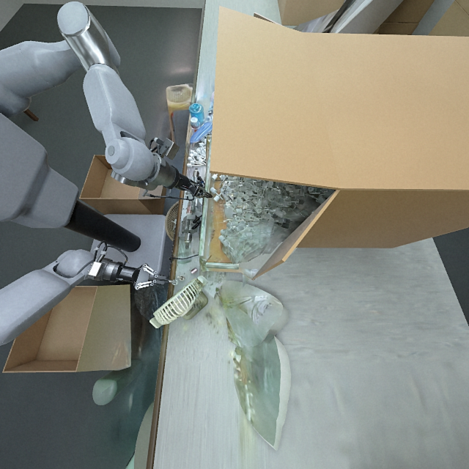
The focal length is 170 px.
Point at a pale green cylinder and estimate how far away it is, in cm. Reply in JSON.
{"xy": [111, 388], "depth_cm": 88.9}
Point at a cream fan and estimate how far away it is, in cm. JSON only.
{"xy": [185, 299], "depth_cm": 55.6}
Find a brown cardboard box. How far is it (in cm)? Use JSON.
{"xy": [372, 111], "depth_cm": 34.6}
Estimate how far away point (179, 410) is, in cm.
57.4
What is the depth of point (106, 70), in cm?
40.6
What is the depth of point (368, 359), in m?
0.633
